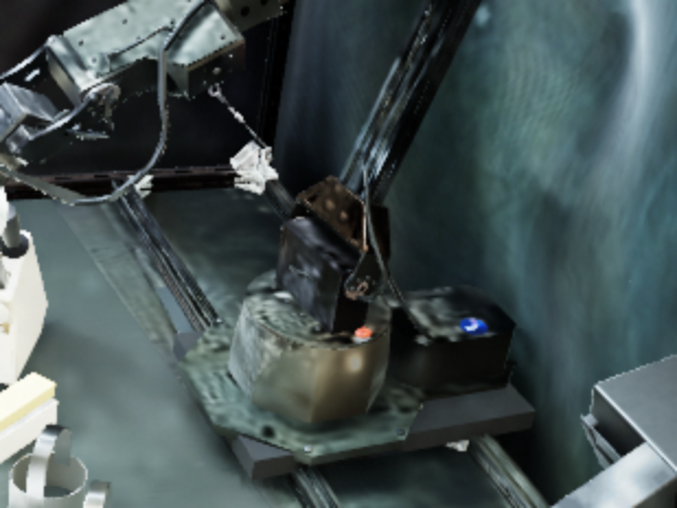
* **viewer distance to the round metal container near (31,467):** 36 inches
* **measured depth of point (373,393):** 43 inches
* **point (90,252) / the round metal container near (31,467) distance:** 16 inches
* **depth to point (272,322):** 41 inches
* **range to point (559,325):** 44 inches
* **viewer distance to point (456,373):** 45 inches
